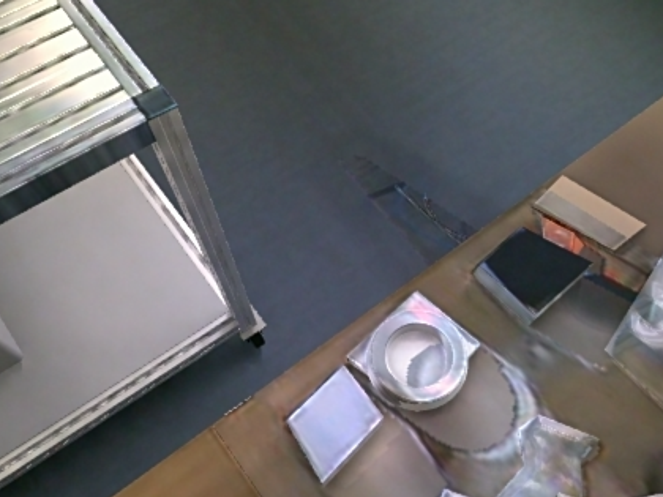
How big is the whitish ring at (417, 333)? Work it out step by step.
Actual size: about 12.5 cm
Opposite edges: (380, 395), (454, 321)
Size in the image = sqrt((454 - 380)^2 + (395 - 321)^2) = 105 px
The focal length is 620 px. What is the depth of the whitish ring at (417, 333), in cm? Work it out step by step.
Distance = focal length * actual size / size in the image = 620 * 12.5 / 105 = 73.8 cm
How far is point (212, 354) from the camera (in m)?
1.496
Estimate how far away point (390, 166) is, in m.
1.728
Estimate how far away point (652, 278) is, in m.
0.778
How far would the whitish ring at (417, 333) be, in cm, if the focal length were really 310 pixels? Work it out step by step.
Distance = focal length * actual size / size in the image = 310 * 12.5 / 105 = 36.9 cm
